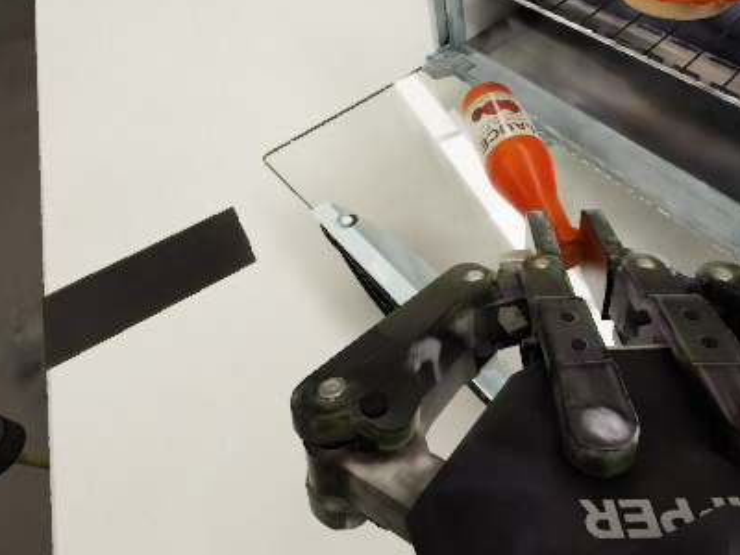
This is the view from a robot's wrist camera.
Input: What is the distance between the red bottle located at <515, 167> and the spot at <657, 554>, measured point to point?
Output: about 0.155 m
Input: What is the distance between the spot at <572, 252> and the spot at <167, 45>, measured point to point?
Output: about 0.427 m
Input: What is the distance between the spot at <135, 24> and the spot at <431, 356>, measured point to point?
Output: about 0.498 m
